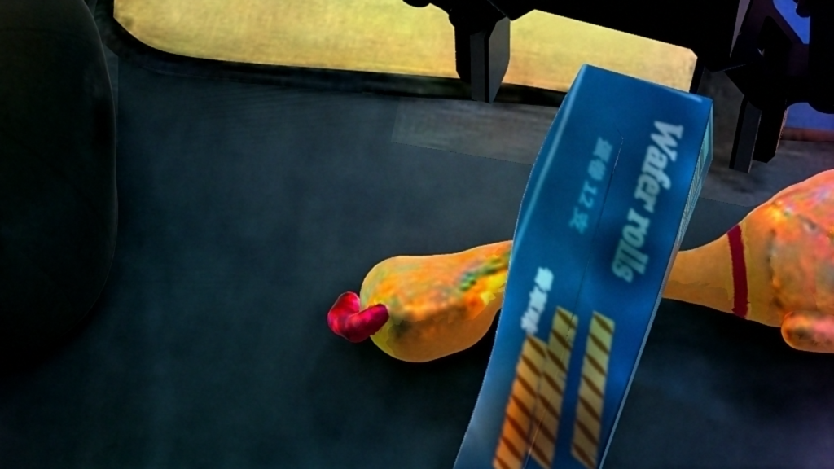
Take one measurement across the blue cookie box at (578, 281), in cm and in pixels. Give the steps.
Real span ≈ 5.6 cm
Edge pixels: (509, 257), (657, 310)
Span in the image = √((657 − 509)² + (310 − 257)²) = 157 px
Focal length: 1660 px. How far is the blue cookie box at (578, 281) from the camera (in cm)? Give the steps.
Distance from the camera = focal length × real span ÷ span in the image = 1660 × 5.6 ÷ 157 = 59.2 cm
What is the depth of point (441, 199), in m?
0.709
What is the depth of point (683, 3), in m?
0.403
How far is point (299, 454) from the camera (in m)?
0.653
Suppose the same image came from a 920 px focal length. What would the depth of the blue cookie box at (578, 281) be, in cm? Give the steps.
Distance from the camera = focal length × real span ÷ span in the image = 920 × 5.6 ÷ 157 = 32.8 cm
